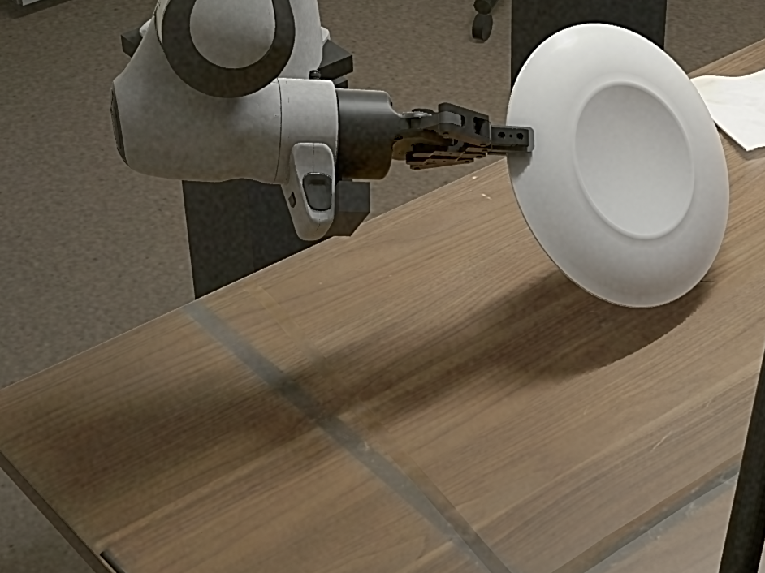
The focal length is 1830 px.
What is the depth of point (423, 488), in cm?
148.0
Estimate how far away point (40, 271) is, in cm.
315.2
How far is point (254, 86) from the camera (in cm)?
139.9
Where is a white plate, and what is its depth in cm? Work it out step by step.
Location: (637, 227)
Opposite edges: (552, 36), (682, 296)
Size in pixels = √((682 - 552)² + (296 - 36)²) = 291 px
Physical size ≈ 26.0 cm
Distance = focal length × physical size / size in pixels = 1830 × 26.0 / 291 = 163.5 cm
